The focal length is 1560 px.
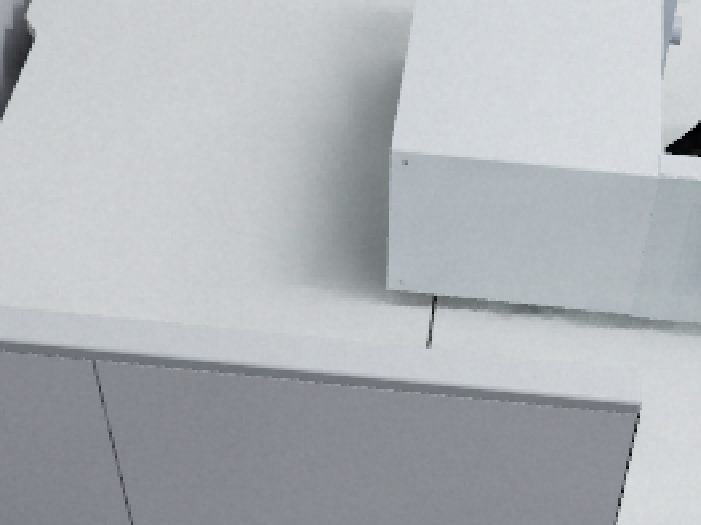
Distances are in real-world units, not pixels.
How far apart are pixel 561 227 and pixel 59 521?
23.41 inches

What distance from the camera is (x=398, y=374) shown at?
1.193m

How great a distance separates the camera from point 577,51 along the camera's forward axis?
66.32 inches

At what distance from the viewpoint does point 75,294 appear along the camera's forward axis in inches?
71.11

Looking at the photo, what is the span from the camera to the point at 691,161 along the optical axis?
5.174 feet

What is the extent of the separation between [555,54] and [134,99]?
597 millimetres

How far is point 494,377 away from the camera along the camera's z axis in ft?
3.903

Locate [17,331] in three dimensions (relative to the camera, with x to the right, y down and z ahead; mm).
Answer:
(-257, 53, 1227)

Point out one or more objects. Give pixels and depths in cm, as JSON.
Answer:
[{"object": "white microwave oven", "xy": [539, 22], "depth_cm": 171.5}]

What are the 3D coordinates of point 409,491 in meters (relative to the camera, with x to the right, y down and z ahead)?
(0.050, 0.192, 1.316)

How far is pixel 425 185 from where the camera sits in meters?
1.627

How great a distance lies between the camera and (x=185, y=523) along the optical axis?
1408mm

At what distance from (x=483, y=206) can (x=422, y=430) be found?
17.68 inches

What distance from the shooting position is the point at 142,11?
83.35 inches
